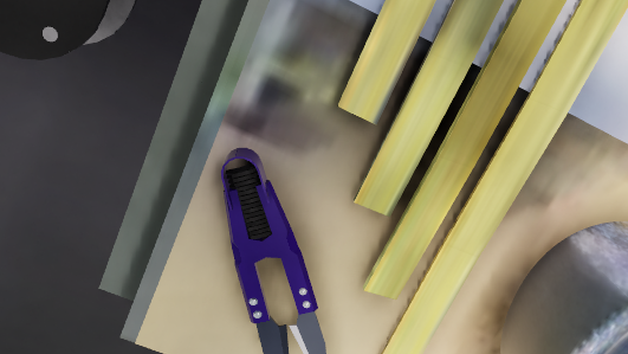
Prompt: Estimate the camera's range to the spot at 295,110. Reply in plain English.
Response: I'd estimate 0.231m.

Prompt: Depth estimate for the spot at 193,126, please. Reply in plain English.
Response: That's 0.262m.

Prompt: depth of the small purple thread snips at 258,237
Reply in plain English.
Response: That's 0.238m.

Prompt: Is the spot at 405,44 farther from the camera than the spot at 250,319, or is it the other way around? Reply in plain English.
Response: The spot at 250,319 is the farther one.

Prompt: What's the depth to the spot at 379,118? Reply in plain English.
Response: That's 0.222m.

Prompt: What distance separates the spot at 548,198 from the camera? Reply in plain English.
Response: The spot at 548,198 sits about 0.241m away.

